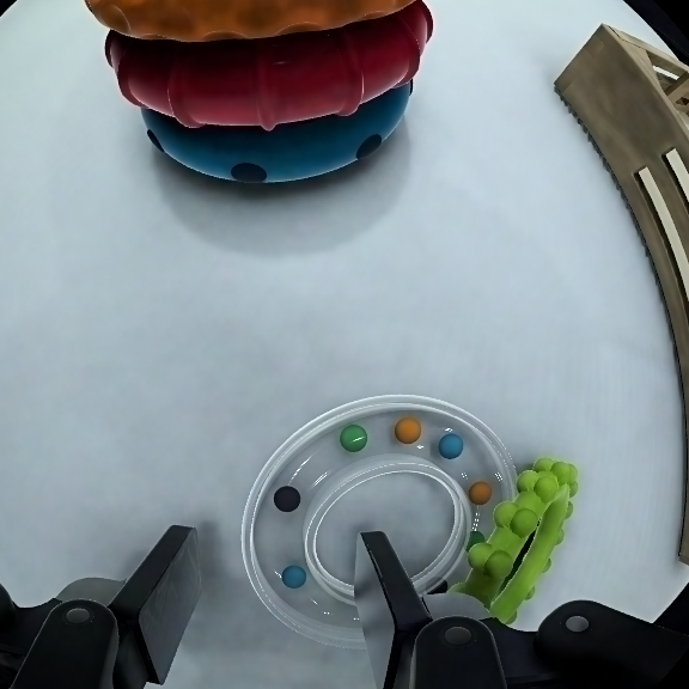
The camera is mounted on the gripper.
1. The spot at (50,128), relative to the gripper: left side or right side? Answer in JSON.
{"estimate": "left"}
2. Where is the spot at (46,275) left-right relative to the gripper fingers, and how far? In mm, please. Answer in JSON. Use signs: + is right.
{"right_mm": -91}
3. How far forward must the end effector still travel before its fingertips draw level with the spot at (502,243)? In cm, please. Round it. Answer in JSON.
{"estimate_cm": 2}
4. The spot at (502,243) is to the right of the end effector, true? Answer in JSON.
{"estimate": true}
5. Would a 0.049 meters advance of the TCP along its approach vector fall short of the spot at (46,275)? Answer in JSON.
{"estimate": false}
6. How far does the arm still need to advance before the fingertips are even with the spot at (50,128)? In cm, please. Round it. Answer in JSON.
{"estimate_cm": 2}
